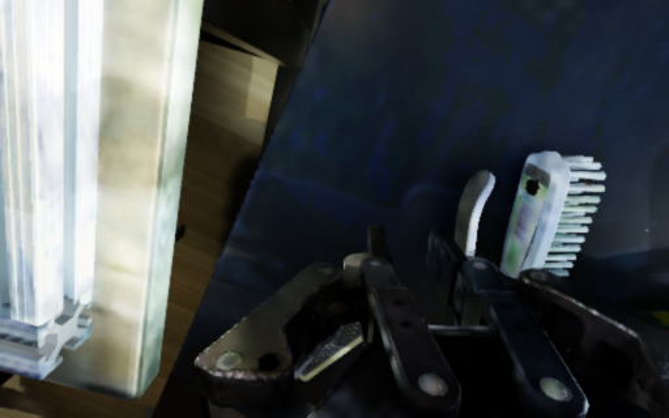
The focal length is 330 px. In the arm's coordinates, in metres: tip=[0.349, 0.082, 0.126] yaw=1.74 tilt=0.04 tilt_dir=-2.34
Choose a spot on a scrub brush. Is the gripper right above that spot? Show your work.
Scrub brush: at (548, 214)
Going straight down, the gripper lands at: (391, 207)
Error right in the image ≈ 0.081 m
Error up in the image ≈ 0.012 m (measured in the arm's xy plane; from this camera angle, the point appears below the landing spot)
Image right, in the arm's axes = (cos(yaw), sin(yaw)) = (cos(1.74), sin(1.74)) = (-0.168, 0.986)
Image up, in the arm's axes = (-sin(yaw), cos(yaw)) = (-0.986, -0.168)
Move = error right × image right + error up × image up = 0.081 × (-0.168, 0.986) + 0.012 × (-0.986, -0.168) = (-0.025, 0.078) m
New position = tip + move = (0.349, 0.082) + (-0.025, 0.078) = (0.324, 0.160) m
Length of the move = √((-0.025)² + 0.078²) = 0.082 m
Lined up (within 0.02 m)? 0.082 ≥ 0.02, so no
